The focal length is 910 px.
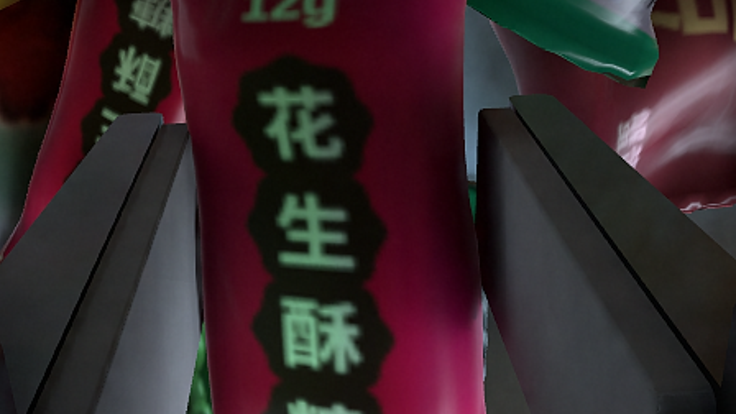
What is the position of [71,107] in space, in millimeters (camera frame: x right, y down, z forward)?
(-45, -15, 135)

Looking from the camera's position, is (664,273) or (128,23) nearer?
(664,273)

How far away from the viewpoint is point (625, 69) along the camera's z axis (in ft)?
0.392

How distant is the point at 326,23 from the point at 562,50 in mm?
47

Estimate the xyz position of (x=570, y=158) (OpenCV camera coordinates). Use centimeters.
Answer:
(1.6, -0.4, 7.2)

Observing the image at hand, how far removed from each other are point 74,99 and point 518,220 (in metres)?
0.086

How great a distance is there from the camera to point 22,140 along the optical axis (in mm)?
151

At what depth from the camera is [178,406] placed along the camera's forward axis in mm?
69

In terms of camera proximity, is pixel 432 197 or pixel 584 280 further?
pixel 432 197

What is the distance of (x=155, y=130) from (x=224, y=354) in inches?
0.83

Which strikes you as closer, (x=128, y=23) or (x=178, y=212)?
(x=178, y=212)

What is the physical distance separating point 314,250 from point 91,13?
73 millimetres

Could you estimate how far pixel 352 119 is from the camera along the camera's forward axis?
0.078m

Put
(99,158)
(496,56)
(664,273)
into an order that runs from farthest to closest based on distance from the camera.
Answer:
(496,56), (99,158), (664,273)

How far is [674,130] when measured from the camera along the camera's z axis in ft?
0.441

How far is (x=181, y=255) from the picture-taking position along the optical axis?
0.243ft

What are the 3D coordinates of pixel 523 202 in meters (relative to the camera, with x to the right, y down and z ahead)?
(0.012, 0.000, 0.070)

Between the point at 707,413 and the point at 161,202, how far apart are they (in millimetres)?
41

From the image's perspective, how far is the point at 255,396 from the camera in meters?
0.080

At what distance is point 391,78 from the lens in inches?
3.07

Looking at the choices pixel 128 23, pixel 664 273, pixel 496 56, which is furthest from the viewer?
pixel 496 56

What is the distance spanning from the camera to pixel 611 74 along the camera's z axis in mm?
118

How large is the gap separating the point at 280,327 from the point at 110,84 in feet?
0.226
